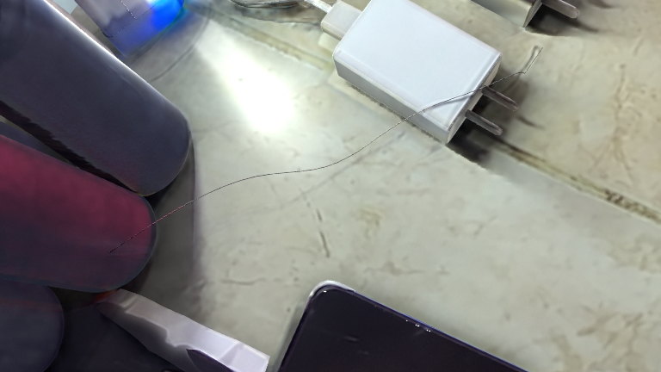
**Question:** Tell me how far into the scene the white charger plug near column 382, row 59 sits, measured from the camera. (in centimetres)
**Answer:** 22 centimetres

**Question:** Is point column 133, row 157 at less than 10 centimetres from the camera?
**Answer:** no

**Question:** If you measured straight from the white charger plug near column 382, row 59 to point column 133, row 157 with a ruler, what would you get? (in centimetres)
**Answer:** 11 centimetres

**Question:** Point column 126, row 202 is how far from the camera? (in centimetres)
**Answer:** 22 centimetres

**Question:** Depth check: is point column 99, row 89 in front of point column 91, row 10 from the camera's point of view?
**Answer:** yes

**Question:** Tell me: point column 574, row 10 or point column 13, row 37, which is nearer the camera?
**Answer:** point column 13, row 37

